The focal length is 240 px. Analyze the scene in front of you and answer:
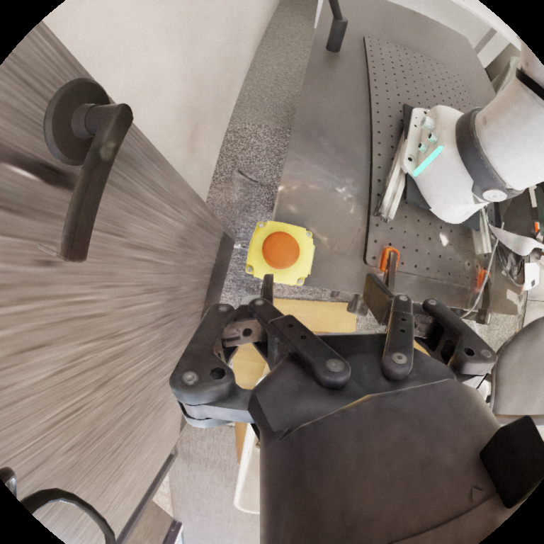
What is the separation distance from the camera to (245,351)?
0.416m

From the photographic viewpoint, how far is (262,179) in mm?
1097

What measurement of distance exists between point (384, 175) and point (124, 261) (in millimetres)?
425

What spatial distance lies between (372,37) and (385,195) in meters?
0.494

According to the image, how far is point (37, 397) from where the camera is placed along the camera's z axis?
14.1 centimetres

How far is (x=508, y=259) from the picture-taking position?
0.322 metres

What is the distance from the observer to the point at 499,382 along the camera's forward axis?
328 millimetres

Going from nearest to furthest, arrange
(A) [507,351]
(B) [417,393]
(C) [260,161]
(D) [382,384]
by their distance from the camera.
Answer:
(B) [417,393] → (D) [382,384] → (A) [507,351] → (C) [260,161]

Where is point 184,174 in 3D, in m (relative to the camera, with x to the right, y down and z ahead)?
(-0.327, -0.364, 0.786)

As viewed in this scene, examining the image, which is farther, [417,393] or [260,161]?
[260,161]

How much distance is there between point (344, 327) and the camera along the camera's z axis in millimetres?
1054

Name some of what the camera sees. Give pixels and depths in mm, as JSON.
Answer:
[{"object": "emergency stop button", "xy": [275, 255], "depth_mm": 243}, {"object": "clamp", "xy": [392, 266], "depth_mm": 304}]

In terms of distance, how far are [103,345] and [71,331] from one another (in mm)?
79

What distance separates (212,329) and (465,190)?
1.105ft

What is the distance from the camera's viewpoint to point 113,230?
0.257 m

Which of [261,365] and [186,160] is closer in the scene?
[261,365]

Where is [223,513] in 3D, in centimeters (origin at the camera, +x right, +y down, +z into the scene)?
(-35.3, 175.3, 103.7)

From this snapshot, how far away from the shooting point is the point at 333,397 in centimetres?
6.8
